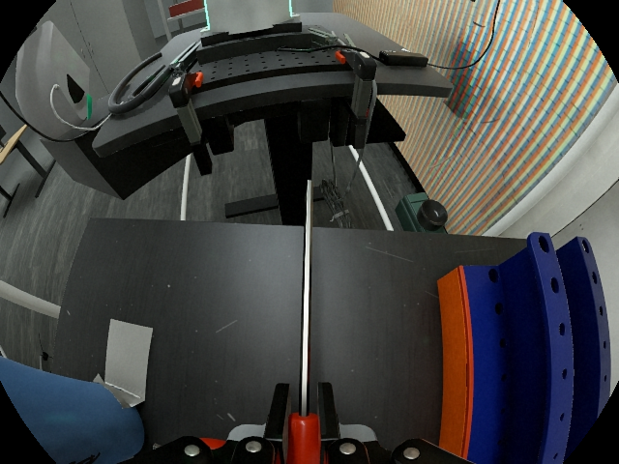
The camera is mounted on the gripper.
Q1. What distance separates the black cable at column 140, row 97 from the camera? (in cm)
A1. Close to 24.4 cm.

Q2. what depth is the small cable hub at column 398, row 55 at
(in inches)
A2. The small cable hub at column 398, row 55 sits about 11.9 in away.

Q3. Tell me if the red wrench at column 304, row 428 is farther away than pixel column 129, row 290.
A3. No

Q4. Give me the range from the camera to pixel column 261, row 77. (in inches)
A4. Roughly 10.9 in from the viewpoint.

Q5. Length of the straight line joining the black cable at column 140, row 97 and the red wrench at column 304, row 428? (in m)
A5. It's about 0.407 m.

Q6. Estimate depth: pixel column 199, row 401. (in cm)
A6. 11.3 cm, roughly.

